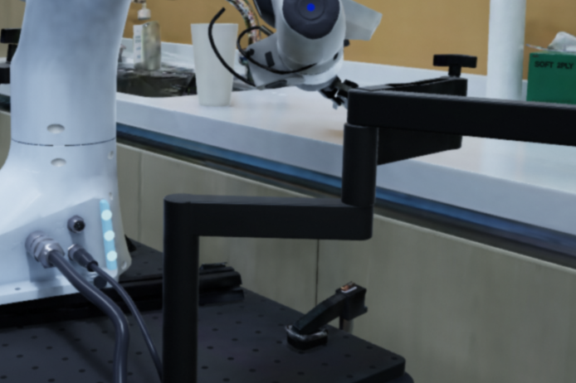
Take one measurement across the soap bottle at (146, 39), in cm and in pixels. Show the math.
Actual size ≈ 12.7 cm
Edge pixels: (146, 22), (148, 69)
Size in the image = √((148 − 146)² + (69 − 22)²) = 47 px
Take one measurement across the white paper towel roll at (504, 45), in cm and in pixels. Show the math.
Actual size ≈ 6.2 cm
Edge pixels: (488, 45), (523, 47)
Size in the image = √((523 − 488)² + (47 − 45)²) = 35 px
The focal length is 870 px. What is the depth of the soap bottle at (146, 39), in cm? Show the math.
Depth = focal length × actual size ÷ size in the image = 870 × 12.7 ÷ 47 = 235.1 cm
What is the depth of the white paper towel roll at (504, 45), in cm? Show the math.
Depth = focal length × actual size ÷ size in the image = 870 × 6.2 ÷ 35 = 154.1 cm
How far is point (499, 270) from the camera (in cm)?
106.7
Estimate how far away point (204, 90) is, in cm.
157.9
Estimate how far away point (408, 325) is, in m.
1.182
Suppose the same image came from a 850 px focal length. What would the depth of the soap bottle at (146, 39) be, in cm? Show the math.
Depth = focal length × actual size ÷ size in the image = 850 × 12.7 ÷ 47 = 229.7 cm
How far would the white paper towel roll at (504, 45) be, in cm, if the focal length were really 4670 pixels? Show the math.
Depth = focal length × actual size ÷ size in the image = 4670 × 6.2 ÷ 35 = 827.3 cm
